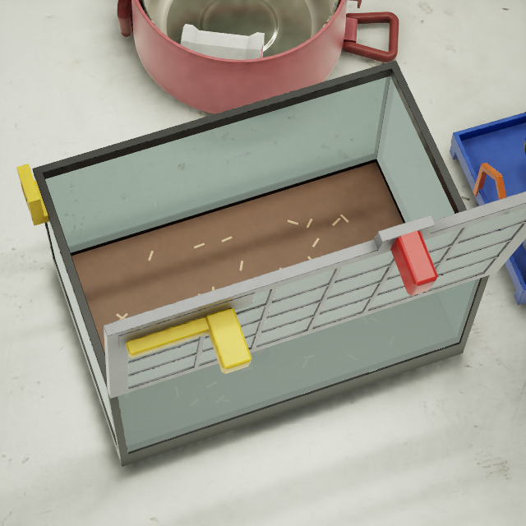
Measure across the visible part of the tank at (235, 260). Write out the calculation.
Actual size ≈ 23.2 cm
Opposite edges: (71, 316), (455, 187)
Apparent size = √((455 − 71)² + (316 − 187)²) = 405 px
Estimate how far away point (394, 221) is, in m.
1.004
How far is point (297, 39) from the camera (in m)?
1.078
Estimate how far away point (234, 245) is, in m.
0.994
